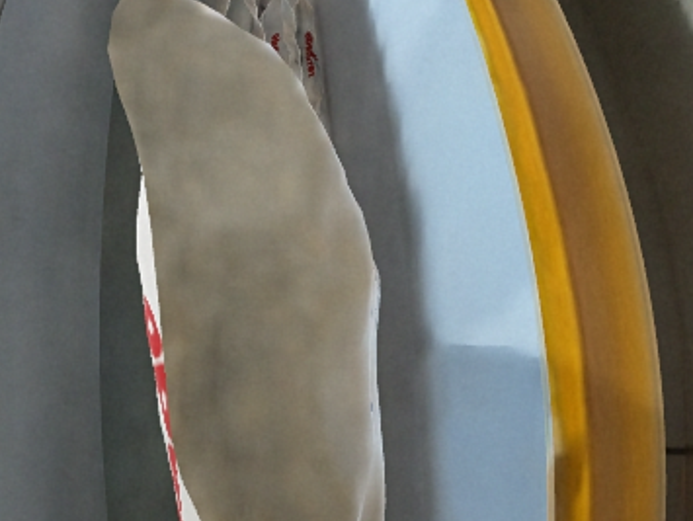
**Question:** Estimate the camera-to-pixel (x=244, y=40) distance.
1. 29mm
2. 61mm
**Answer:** 2.

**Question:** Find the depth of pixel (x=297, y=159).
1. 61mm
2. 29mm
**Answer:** 1.

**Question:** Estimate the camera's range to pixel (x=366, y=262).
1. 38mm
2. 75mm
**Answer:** 2.

